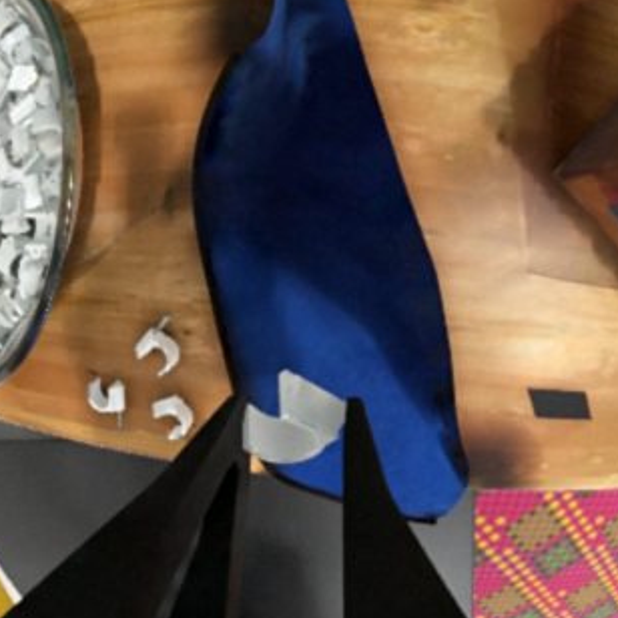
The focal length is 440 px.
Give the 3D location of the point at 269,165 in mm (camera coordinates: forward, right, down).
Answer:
(198, -19, -66)

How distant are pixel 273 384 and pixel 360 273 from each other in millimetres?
73

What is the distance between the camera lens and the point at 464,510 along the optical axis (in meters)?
0.307

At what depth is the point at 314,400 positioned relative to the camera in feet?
0.302

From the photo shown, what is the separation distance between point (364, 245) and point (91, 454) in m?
0.300

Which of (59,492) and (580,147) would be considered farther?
(59,492)

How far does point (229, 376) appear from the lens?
0.233 meters

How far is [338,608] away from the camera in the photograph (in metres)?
0.356

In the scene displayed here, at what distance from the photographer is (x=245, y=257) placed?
8.43 inches

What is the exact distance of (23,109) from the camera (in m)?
0.173

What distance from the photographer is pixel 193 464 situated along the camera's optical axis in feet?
0.250

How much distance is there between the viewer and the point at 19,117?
174 mm

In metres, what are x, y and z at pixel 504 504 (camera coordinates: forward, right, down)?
(0.580, 0.291, 0.297)

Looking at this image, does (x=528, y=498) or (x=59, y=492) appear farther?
(x=528, y=498)

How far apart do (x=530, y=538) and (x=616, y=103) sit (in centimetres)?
67.5

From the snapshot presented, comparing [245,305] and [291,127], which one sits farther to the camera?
[245,305]

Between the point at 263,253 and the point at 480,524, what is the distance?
1.959 ft
